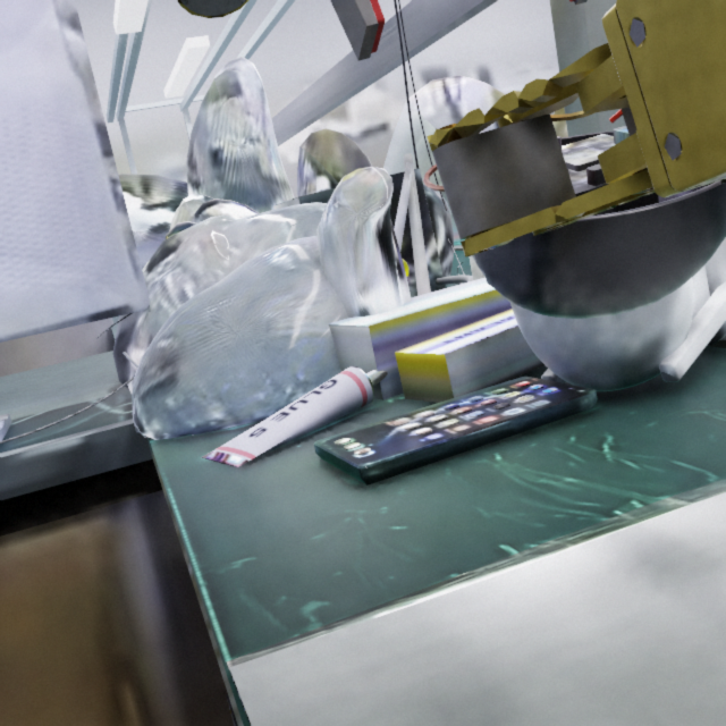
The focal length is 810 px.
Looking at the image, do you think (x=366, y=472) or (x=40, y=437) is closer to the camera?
(x=366, y=472)

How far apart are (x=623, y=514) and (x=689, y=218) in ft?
0.515

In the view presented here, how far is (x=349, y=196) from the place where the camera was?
2.227ft

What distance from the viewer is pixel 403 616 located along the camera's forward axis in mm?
295

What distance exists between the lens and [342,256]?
68.0 cm

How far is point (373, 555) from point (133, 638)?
21.02 inches

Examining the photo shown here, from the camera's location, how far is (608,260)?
0.242 metres

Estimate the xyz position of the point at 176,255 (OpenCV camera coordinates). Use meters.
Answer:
(-0.209, -0.120, 0.904)

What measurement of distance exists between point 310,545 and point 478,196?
0.752 ft

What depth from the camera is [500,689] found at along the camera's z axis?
24.2cm

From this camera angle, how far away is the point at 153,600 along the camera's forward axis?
80.5 centimetres

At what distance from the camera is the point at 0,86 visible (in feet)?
2.555

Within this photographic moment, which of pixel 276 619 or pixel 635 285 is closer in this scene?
pixel 635 285

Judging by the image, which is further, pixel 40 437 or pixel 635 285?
pixel 40 437

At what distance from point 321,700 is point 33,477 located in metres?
0.534

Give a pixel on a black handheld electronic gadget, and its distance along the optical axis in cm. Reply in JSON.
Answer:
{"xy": [470, 424], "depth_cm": 48.4}

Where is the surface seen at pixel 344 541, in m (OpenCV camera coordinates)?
(-0.009, 0.084, 0.382)

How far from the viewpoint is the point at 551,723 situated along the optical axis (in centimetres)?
22.2
